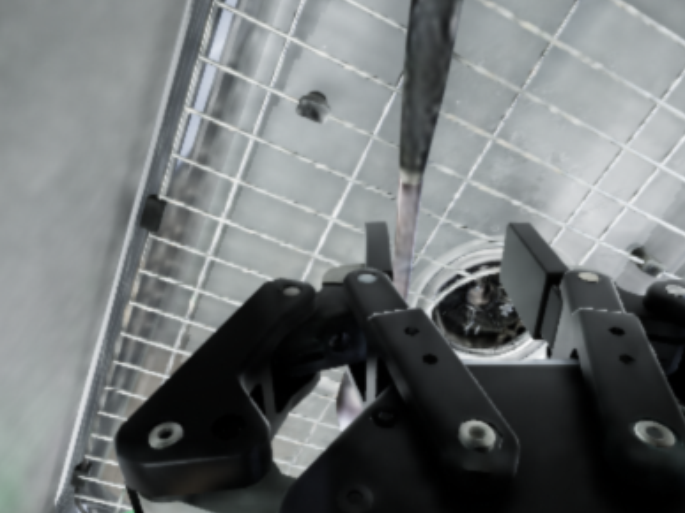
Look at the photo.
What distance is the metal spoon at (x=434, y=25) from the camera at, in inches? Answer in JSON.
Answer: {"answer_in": 9.1}
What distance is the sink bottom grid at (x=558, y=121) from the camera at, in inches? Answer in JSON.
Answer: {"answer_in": 11.6}
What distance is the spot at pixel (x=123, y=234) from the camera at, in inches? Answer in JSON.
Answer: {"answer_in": 11.4}
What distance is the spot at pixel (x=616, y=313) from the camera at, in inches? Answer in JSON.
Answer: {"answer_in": 3.9}
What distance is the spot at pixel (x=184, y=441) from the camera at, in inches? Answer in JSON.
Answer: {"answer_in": 3.0}
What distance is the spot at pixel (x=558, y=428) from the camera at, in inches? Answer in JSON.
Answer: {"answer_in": 3.2}
